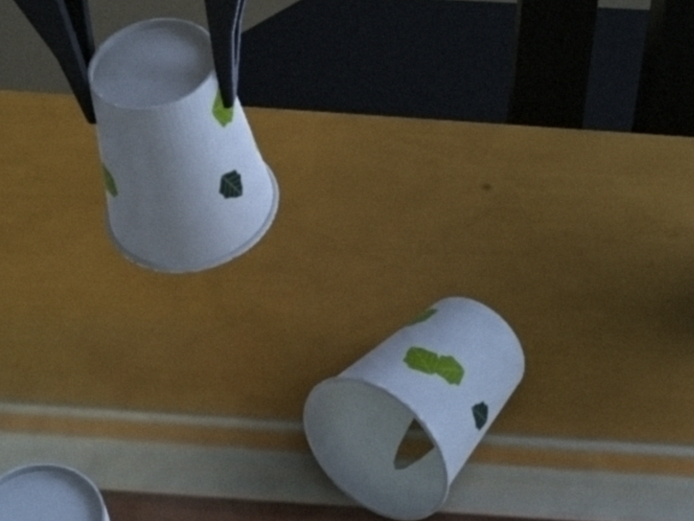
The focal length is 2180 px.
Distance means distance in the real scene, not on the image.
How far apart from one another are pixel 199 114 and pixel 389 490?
0.212m

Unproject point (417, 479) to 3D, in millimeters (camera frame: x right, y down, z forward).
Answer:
(31, 96, 958)

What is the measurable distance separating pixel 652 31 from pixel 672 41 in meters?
0.057

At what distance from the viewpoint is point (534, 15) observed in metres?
1.460

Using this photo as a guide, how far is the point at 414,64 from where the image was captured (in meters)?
1.855

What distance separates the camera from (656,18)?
150.3cm

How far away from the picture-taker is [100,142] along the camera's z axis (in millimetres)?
858

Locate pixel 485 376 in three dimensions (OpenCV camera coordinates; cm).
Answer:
(5.9, 5.0, 94.0)

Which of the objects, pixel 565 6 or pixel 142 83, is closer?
pixel 142 83

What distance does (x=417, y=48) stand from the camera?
1.868m

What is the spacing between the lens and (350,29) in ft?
6.178

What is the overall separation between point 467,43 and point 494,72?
4.2 centimetres

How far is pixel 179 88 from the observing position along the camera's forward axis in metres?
0.837

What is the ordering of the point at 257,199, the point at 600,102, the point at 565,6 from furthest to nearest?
the point at 600,102 > the point at 565,6 > the point at 257,199

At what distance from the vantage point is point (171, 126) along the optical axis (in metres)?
0.832

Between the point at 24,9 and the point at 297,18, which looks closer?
the point at 24,9

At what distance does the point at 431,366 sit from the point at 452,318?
3.7cm
